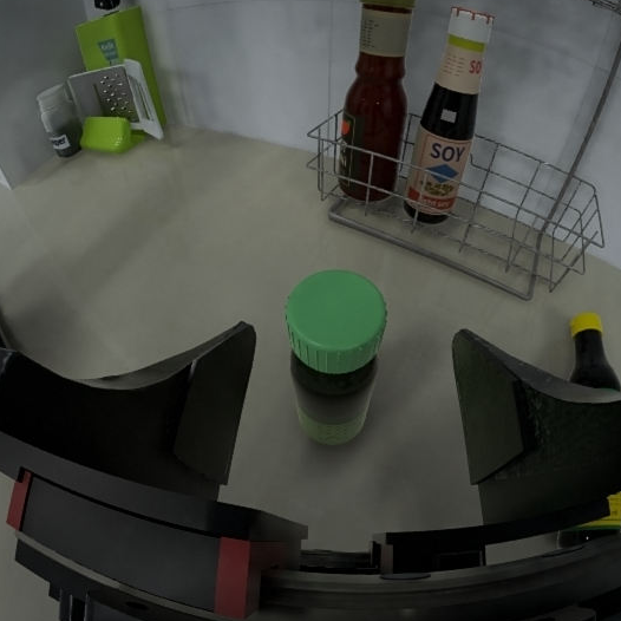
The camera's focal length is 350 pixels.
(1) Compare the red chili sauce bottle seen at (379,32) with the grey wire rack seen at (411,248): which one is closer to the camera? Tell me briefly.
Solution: the red chili sauce bottle
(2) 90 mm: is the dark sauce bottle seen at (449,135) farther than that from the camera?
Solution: Yes
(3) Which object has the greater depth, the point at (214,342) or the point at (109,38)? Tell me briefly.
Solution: Looks like the point at (109,38).
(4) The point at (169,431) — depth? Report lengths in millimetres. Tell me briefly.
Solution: About 86 mm from the camera.
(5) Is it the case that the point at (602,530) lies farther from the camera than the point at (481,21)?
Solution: No
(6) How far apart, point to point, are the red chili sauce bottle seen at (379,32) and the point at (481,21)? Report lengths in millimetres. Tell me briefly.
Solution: About 74 mm apart.
